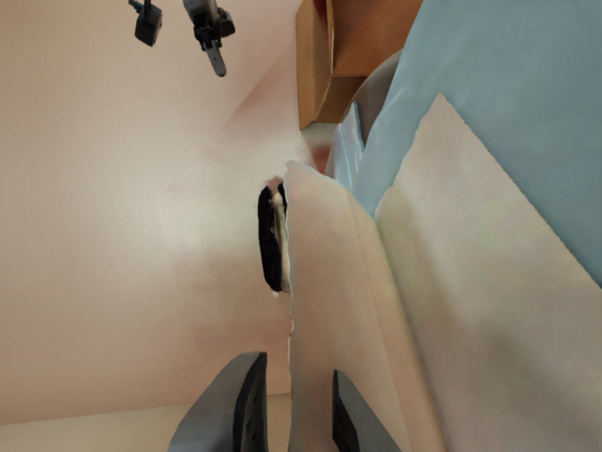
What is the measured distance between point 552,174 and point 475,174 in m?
0.037

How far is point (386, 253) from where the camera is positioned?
25.2cm

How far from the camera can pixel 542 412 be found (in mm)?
107

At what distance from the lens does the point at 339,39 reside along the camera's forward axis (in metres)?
0.378

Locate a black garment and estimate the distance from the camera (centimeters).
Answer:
(267, 206), 60.4 centimeters

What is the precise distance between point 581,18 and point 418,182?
11.0 cm

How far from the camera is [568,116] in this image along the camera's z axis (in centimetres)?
9.6

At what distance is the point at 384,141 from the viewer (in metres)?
0.252

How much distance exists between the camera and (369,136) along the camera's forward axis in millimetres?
289

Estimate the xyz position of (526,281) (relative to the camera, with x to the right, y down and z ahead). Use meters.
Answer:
(0.104, 0.025, 0.112)

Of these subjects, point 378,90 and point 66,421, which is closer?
point 378,90

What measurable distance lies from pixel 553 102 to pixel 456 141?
0.051 m

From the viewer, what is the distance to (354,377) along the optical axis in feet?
0.422

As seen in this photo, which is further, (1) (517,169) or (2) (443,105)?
(2) (443,105)

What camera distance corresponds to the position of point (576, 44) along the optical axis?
9.3 cm

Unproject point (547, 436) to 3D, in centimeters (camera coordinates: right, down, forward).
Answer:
(10.7, 9.1, 10.6)

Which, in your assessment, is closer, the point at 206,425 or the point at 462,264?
the point at 206,425

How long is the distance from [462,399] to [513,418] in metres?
0.037
